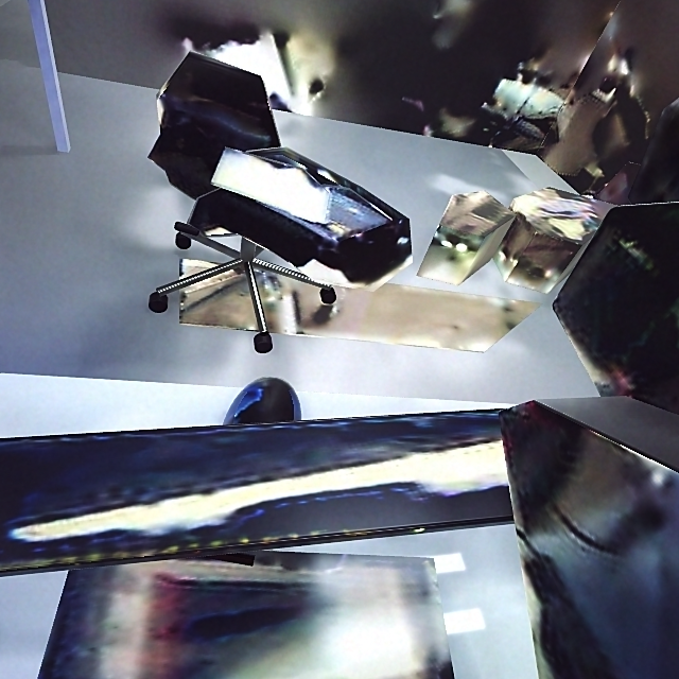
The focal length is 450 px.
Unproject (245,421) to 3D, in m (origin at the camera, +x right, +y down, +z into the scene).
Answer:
(-0.064, 0.056, 0.304)

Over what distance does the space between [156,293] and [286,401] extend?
1191 mm

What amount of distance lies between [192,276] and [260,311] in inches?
9.73

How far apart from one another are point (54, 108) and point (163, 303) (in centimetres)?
110.6

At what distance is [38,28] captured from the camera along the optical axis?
160.8 cm

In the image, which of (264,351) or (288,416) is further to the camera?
(264,351)

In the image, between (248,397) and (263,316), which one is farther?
(263,316)

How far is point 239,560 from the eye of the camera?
0.773 ft

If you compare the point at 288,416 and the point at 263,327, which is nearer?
the point at 288,416

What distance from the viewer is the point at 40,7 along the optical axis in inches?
61.77

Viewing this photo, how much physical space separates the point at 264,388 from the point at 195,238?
1380 millimetres

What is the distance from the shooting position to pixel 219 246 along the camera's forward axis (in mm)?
1528

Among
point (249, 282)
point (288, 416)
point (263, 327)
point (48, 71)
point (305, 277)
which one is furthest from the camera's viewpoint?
point (48, 71)

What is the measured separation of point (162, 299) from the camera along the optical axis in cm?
137.0

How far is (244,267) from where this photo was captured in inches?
57.96

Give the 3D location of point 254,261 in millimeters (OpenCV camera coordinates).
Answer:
(-285, -261, 1491)

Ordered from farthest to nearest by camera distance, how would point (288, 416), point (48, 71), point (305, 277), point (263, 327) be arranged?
point (48, 71)
point (305, 277)
point (263, 327)
point (288, 416)

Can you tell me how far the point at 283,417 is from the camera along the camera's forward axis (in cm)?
31.4

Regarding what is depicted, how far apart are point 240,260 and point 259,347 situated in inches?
12.61

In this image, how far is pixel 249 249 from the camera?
144.3 centimetres

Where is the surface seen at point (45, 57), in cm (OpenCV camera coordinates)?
(-110.4, -105.6, 167.3)

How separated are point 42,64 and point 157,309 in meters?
1.140

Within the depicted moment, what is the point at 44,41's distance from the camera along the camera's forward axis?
1.638 metres
